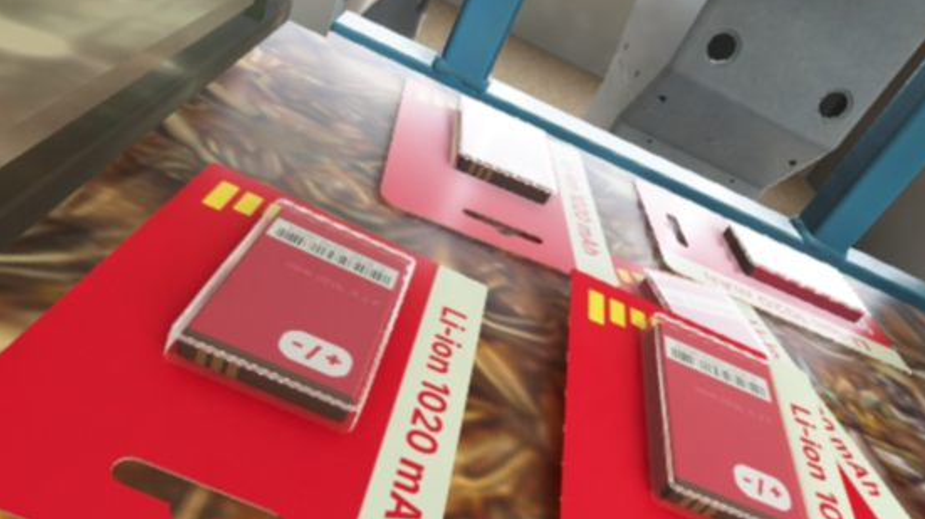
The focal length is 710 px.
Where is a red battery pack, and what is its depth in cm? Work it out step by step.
Pixel: (309, 375)
Endpoints: (43, 313), (453, 467)
Span in the image = sqrt((453 - 43)**2 + (467 - 313)**2) = 438 px
Physical span ~ 8.0 cm
Distance from the camera = focal length * physical span / span in the image = 710 * 8.0 / 438 = 13.0 cm
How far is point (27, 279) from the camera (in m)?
0.13
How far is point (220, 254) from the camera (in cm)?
15.8
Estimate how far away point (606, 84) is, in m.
0.82
